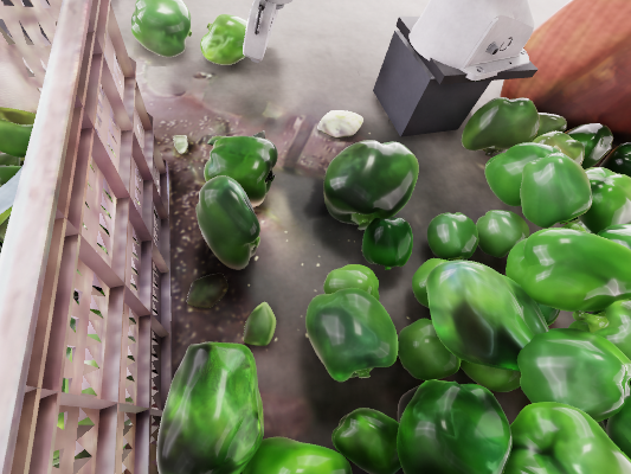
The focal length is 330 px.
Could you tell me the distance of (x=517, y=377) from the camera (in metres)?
0.376

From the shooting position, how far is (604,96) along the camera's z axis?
601 millimetres

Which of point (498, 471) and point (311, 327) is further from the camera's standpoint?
point (311, 327)

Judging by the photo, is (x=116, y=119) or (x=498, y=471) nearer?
(x=498, y=471)

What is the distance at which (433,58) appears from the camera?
542 mm

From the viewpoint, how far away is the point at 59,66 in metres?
0.191

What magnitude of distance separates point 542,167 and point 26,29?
58.8 centimetres

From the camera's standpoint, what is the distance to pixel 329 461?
275 mm

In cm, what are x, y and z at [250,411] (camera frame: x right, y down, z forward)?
(-5.8, 15.5, 28.9)

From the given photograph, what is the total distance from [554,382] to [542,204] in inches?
8.22

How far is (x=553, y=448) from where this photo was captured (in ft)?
0.804

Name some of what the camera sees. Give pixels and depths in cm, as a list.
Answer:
- green bell pepper [207,414]: 26.8 cm

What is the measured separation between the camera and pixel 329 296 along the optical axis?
1.168 feet

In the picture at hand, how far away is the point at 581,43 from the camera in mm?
621

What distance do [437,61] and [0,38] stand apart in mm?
573

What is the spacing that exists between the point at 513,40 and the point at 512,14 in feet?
0.202

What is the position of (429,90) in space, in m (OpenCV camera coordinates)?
(0.194, -0.250, 0.562)

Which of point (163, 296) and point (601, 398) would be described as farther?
point (163, 296)
